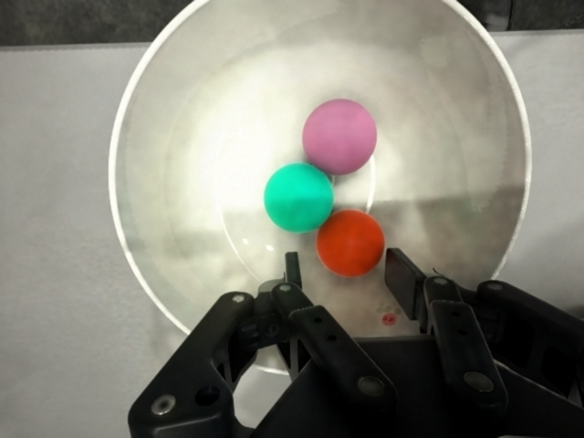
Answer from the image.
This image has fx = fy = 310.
the green ball @ (306, 192) range from camera: 0.16 m
pixel (453, 202) z distance from camera: 0.17 m
closer to viewer the purple ball @ (333, 144) vs pixel (397, 311): the purple ball @ (333, 144)
the green ball @ (306, 192) to the purple ball @ (333, 144) straight line: 0.03 m
measured depth of the orange red ball @ (339, 251): 0.16 m
pixel (306, 57) distance to camera: 0.16 m
